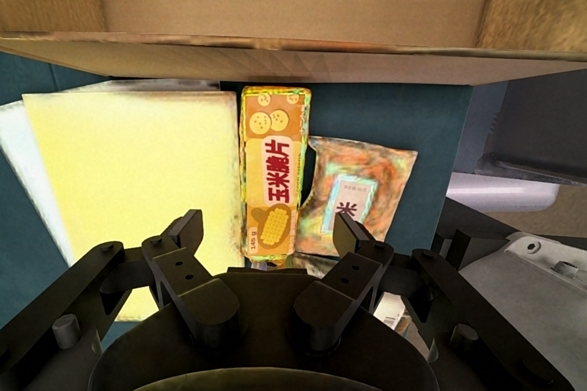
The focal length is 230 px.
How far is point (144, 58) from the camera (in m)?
0.154
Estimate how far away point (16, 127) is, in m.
0.244
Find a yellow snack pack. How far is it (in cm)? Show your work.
Pixel: (268, 170)
Opposite edges: (265, 262), (277, 86)
Size in pixels = √((277 − 265)² + (262 − 86)²) = 176 px
Real size ≈ 17.0 cm
Distance = focal length × real size / size in pixels = 230 × 17.0 / 176 = 22.2 cm
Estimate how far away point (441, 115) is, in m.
0.237
